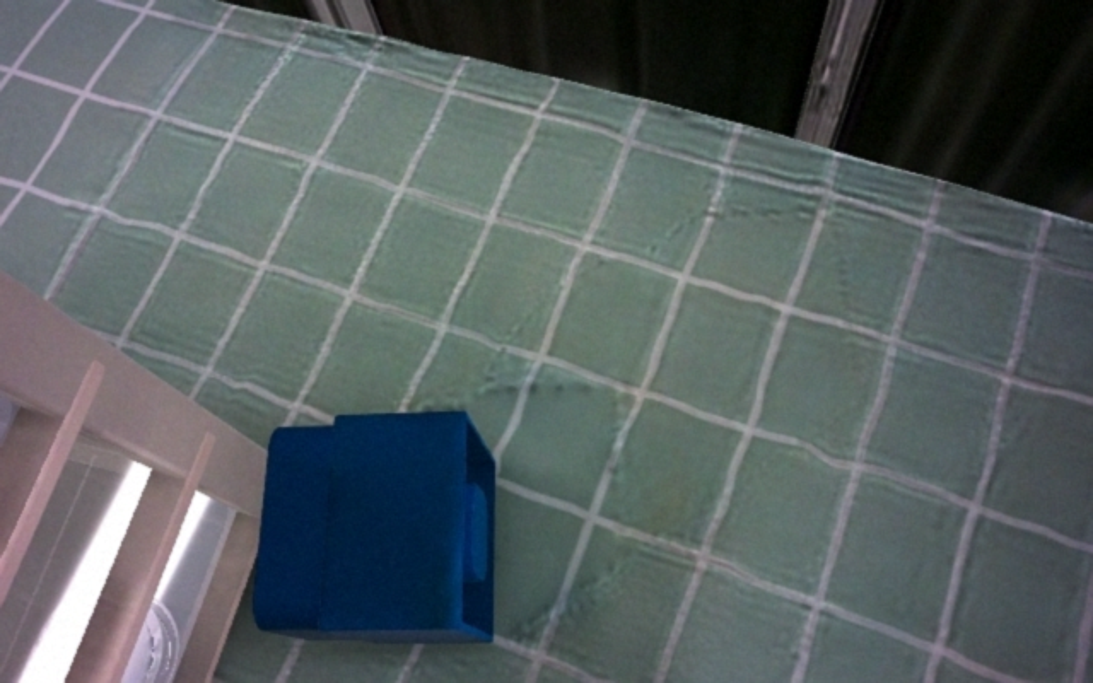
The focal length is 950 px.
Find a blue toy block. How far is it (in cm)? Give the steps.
Pixel: (337, 562)
Opposite edges: (374, 413), (374, 643)
Apparent span = 643 - 413 = 230 px
Real span ≈ 6.8 cm
Depth = focal length * real span / apparent span = 950 * 6.8 / 230 = 28.1 cm
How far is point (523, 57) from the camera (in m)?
0.868
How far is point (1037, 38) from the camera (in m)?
0.565
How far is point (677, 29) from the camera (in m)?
0.745
